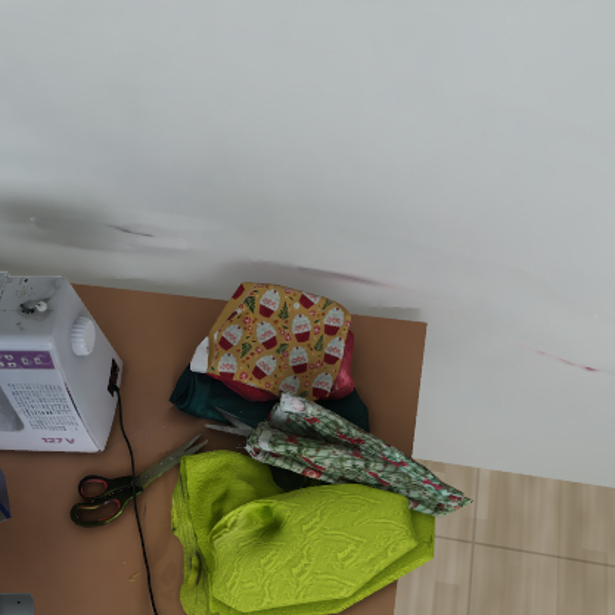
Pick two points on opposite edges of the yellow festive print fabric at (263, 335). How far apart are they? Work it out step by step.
True span ≈ 21.6 cm
Opposite edges: (215, 321), (341, 358)
Apparent span = √((341 − 215)² + (358 − 321)²) = 131 px
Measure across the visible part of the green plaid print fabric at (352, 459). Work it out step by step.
True span ≈ 32.4 cm
Opposite edges: (263, 421), (462, 507)
Apparent span = √((462 − 263)² + (507 − 421)²) = 217 px
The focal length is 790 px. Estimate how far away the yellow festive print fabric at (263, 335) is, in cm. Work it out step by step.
Depth = focal length × true span / apparent span = 790 × 21.6 / 131 = 130.3 cm
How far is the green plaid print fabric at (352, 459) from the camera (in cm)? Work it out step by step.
Depth = focal length × true span / apparent span = 790 × 32.4 / 217 = 118.0 cm
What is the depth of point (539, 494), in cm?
194.8
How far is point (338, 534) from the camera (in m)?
1.132
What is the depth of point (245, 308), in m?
1.293
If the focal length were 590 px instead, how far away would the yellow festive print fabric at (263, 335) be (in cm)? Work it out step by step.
Depth = focal length × true span / apparent span = 590 × 21.6 / 131 = 97.3 cm
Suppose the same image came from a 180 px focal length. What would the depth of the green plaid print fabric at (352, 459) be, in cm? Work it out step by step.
Depth = focal length × true span / apparent span = 180 × 32.4 / 217 = 26.9 cm
